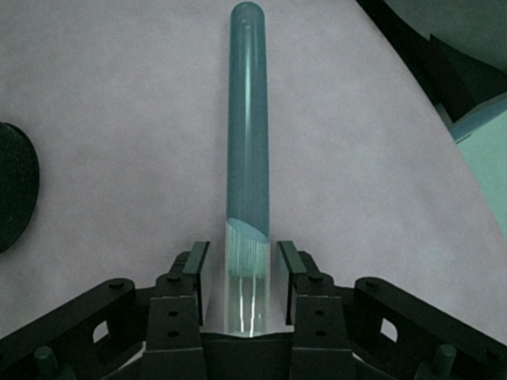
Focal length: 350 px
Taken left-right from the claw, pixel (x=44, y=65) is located 12.9 cm left.
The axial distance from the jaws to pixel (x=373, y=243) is 1.8 cm.
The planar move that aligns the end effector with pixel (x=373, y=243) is 6.6 cm right and 0.3 cm up.
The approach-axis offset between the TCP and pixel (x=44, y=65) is 6.5 cm.
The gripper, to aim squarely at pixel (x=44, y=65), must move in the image up.
